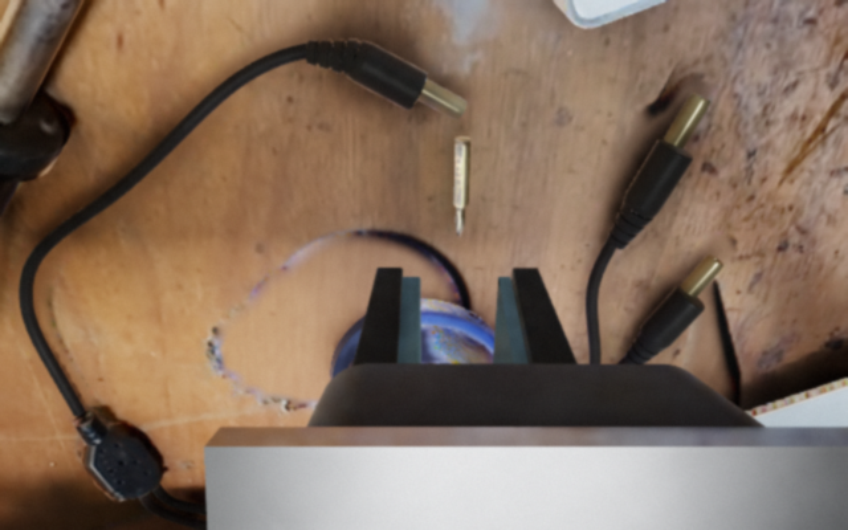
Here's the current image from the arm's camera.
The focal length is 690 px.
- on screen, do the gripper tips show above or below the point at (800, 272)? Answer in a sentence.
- The gripper tips appear below the point at (800, 272) in the image.
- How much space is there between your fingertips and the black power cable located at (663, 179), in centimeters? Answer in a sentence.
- The distance separating the black power cable located at (663, 179) from the fingertips is 8.2cm.
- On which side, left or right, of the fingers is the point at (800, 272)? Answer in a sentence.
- The point at (800, 272) lies to the gripper's right.
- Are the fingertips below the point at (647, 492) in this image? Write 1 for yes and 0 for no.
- 0.
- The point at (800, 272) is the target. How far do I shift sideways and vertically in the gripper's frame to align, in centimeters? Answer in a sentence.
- The alignment correction needed for the point at (800, 272) in gripper coordinates is 10.3cm to the right and 2.9cm down.
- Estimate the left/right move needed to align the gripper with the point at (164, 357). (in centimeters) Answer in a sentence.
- Seen from the wrist camera, the point at (164, 357) is offset from the fingertips by 8.6cm to the left.
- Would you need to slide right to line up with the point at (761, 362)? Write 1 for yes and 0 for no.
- 1
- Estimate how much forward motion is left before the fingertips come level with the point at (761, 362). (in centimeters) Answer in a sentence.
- In the pointing direction, the distance still to close between the jaws and the point at (761, 362) is 7.2cm.
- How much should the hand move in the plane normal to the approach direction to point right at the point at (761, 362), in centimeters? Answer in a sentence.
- In gripper coordinates, pointing the fingers straight at the point at (761, 362) calls for a shift of 10.0cm to the right and 6.2cm down.
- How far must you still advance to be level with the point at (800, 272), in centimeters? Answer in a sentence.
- The fingertips would draw even with the point at (800, 272) after a forward move of 7.2cm.
